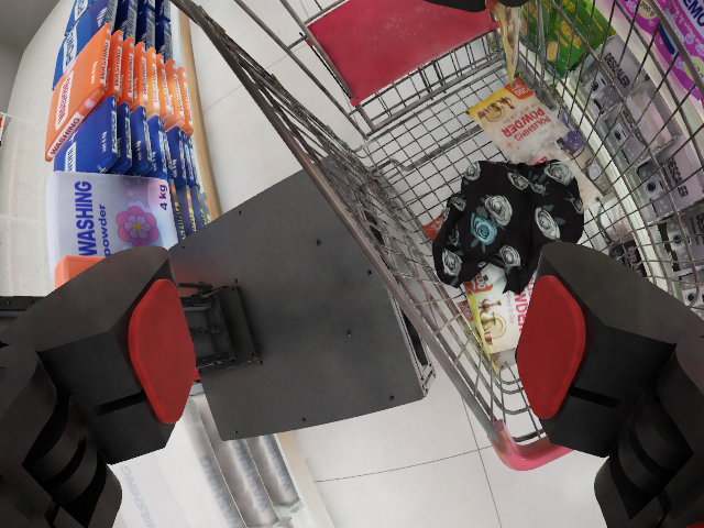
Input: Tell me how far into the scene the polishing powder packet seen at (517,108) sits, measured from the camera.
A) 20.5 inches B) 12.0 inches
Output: A
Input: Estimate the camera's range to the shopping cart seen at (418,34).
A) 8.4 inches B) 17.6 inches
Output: B
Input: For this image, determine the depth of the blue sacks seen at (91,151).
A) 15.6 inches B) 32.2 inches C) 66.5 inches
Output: B
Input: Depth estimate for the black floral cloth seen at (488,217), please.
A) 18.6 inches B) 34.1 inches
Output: A
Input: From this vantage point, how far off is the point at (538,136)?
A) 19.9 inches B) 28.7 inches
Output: A
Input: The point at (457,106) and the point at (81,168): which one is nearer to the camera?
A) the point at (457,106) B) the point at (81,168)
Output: B
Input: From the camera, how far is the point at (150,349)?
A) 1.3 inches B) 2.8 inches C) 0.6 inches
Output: B
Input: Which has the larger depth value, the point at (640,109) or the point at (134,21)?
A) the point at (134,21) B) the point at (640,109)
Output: A
